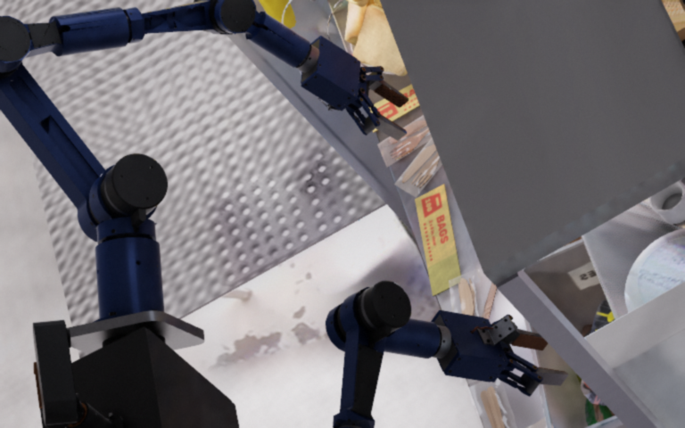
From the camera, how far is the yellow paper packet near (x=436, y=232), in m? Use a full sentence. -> The distance between the lens and the yellow paper packet near (x=436, y=232) is 4.11 metres.
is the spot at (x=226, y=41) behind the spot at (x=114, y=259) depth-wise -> yes
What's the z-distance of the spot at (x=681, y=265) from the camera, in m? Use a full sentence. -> The estimated depth of the spot at (x=681, y=265) from the camera is 3.29 metres.
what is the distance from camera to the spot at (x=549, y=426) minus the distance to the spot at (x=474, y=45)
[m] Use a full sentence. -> In this image, the spot at (x=549, y=426) is behind the spot at (x=474, y=45) by roughly 0.57 metres.
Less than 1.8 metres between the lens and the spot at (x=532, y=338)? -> no
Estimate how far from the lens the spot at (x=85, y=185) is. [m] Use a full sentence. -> The distance from the camera to the spot at (x=85, y=185) is 3.91 metres.
